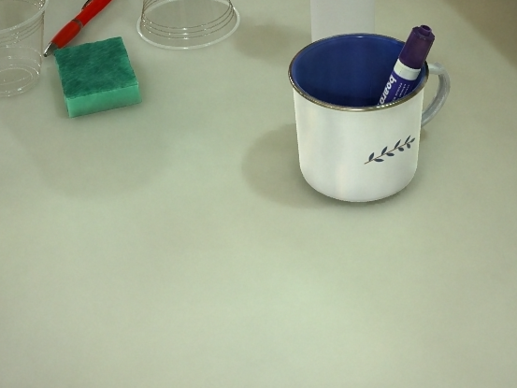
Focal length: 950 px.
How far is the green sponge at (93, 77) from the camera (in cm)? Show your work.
Physical span ≈ 5.8 cm
Edge pixels: (61, 84), (132, 69)
Span in pixels = sqrt((132 - 61)^2 + (84 - 69)^2) = 73 px
Depth = focal length * physical span / span in pixels = 950 * 5.8 / 73 = 75.5 cm
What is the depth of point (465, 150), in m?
0.726
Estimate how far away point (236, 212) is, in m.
0.678
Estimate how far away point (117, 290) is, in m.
0.623
